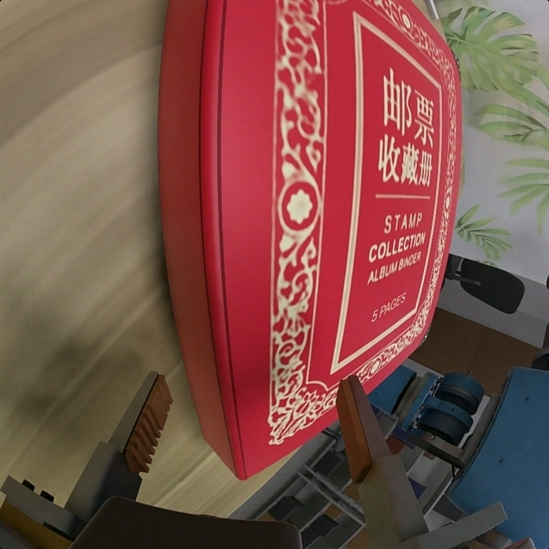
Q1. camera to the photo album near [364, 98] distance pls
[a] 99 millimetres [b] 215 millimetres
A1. a

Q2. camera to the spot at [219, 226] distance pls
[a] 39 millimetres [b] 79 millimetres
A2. b

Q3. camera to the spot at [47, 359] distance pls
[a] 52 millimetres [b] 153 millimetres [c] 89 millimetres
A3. c

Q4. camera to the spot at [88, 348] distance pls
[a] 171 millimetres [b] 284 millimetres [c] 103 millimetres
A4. c

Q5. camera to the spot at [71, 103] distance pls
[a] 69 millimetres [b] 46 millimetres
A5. a

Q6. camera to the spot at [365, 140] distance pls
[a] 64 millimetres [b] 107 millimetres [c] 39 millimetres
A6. b

